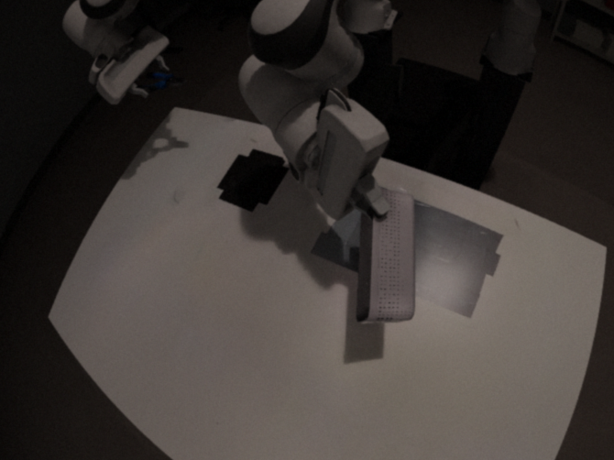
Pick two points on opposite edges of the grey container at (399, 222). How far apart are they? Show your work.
True size ≈ 16.3 cm
Edge pixels: (385, 188), (385, 322)
Apparent size = 322 − 188 = 134 px
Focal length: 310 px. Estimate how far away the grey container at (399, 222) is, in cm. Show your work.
Distance from the camera = focal length × true size / apparent size = 310 × 16.3 / 134 = 37.7 cm
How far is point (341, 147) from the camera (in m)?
0.32
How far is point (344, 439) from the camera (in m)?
0.42
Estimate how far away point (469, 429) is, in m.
0.40
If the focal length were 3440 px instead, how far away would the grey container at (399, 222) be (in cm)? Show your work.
Distance from the camera = focal length × true size / apparent size = 3440 × 16.3 / 134 = 418.4 cm
